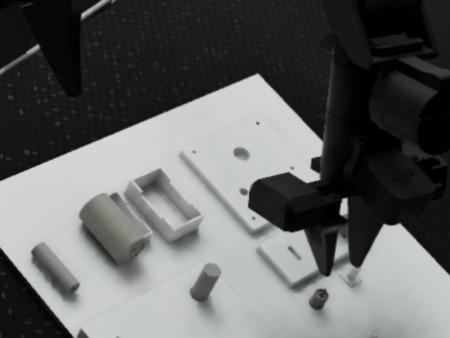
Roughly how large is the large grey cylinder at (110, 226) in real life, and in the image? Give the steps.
Actual span ≈ 6.5 cm
Edges: (88, 201), (137, 256)
Apparent span = √((137 - 88)² + (256 - 201)²) = 74 px
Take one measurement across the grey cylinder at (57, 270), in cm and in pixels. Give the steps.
Actual span ≈ 5.2 cm
Edges: (36, 246), (75, 291)
Apparent span = √((75 - 36)² + (291 - 246)²) = 60 px
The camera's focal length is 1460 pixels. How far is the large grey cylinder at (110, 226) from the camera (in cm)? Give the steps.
Depth = focal length · actual span / apparent span = 1460 · 6.5 / 74 = 128.2 cm
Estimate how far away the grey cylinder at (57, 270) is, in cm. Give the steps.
Depth = focal length · actual span / apparent span = 1460 · 5.2 / 60 = 126.5 cm
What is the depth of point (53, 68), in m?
1.03
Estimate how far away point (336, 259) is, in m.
1.39
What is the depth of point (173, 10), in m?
1.56
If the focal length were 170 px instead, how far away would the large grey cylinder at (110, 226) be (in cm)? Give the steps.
Depth = focal length · actual span / apparent span = 170 · 6.5 / 74 = 14.9 cm
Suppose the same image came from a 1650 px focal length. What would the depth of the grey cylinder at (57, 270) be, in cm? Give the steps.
Depth = focal length · actual span / apparent span = 1650 · 5.2 / 60 = 143.0 cm
